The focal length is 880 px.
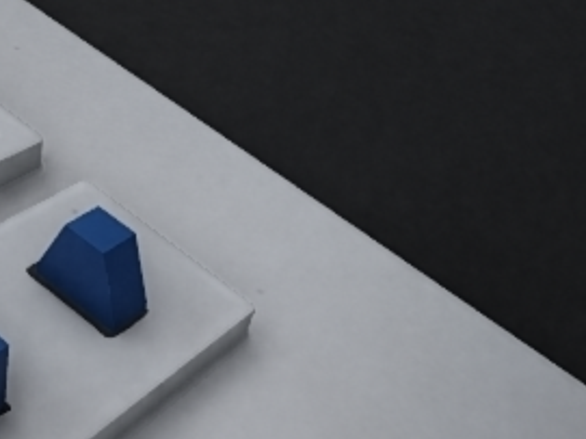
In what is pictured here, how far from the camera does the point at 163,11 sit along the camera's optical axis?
11.47 inches

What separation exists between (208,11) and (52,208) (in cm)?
13.3

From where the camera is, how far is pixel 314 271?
8.19 inches

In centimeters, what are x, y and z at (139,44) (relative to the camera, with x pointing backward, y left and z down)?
(-27.3, 4.7, -5.3)

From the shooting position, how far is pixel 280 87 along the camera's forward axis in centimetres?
27.6

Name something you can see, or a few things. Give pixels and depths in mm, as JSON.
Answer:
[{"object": "blue small block", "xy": [89, 269], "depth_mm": 160}]

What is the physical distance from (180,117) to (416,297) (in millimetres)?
80

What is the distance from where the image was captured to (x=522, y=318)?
0.741ft

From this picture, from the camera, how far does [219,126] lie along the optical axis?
252 millimetres

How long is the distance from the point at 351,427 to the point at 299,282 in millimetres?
41

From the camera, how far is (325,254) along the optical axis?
0.214 m

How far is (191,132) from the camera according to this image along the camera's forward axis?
0.236 meters

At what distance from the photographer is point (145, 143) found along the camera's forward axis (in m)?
0.227

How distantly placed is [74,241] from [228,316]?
3.6 cm

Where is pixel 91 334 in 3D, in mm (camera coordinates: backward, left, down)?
(-163, 38, 22)
